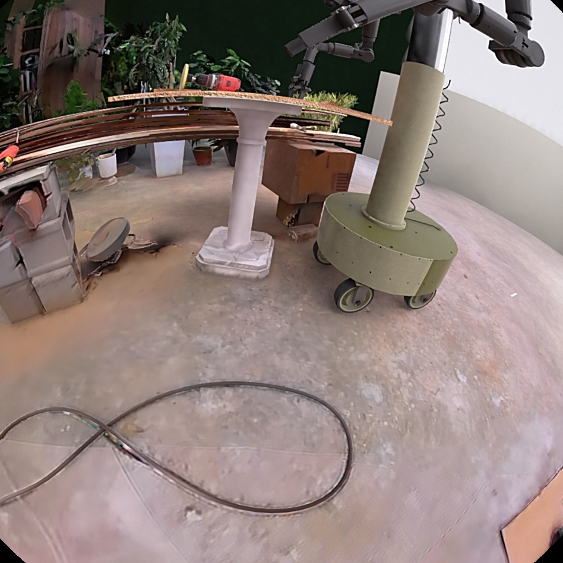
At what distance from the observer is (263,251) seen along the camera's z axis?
3.883ft

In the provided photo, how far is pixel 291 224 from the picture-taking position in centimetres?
151.4

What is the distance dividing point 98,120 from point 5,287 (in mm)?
723

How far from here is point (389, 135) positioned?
0.761 m

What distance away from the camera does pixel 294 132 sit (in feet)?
3.839

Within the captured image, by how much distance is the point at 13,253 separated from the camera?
0.579 metres

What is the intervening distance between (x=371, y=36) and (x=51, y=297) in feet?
5.961

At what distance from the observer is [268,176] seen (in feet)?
4.666

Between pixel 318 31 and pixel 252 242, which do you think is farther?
pixel 252 242

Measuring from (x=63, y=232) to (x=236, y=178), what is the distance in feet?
2.251

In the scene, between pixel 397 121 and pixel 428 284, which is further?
pixel 428 284

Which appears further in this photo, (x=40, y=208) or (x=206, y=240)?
(x=206, y=240)

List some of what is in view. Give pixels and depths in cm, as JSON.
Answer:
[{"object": "dark board", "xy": [200, 116], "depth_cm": 96.3}, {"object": "grey concrete block", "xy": [63, 281], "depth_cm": 76.3}, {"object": "potted plant", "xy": [142, 48], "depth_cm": 119.7}, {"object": "dark cord", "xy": [242, 508], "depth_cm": 45.1}, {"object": "white pedestal", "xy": [225, 257], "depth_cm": 110.6}]

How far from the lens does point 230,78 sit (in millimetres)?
667

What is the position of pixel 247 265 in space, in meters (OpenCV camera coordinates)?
(-0.139, -0.065, 1.089)

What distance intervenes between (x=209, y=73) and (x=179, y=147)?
2.461 ft

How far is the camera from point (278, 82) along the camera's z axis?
1.952 meters

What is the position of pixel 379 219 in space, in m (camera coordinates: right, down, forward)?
(0.360, -0.227, 0.914)
